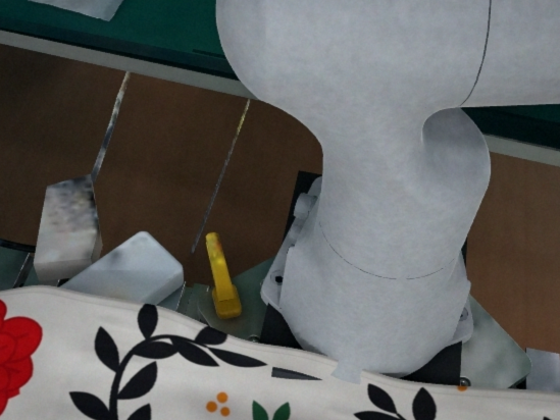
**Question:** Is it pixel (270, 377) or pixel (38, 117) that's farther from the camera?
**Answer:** pixel (38, 117)

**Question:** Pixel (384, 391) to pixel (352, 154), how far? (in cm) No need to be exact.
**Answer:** 27

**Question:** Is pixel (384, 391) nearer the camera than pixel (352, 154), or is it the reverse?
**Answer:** pixel (352, 154)

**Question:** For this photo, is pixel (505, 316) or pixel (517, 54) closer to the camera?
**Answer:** pixel (517, 54)

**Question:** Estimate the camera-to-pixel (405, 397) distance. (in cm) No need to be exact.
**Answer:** 65

